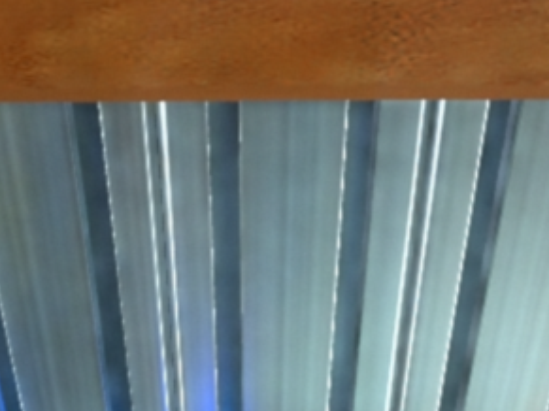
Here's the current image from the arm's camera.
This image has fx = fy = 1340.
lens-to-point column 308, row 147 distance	39.3 cm
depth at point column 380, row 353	46.3 cm
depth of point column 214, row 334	45.2 cm
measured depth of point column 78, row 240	41.6 cm
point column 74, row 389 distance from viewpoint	46.9 cm
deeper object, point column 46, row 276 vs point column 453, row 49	point column 46, row 276
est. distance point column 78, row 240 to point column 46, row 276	2.0 cm
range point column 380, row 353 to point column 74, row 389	10.8 cm
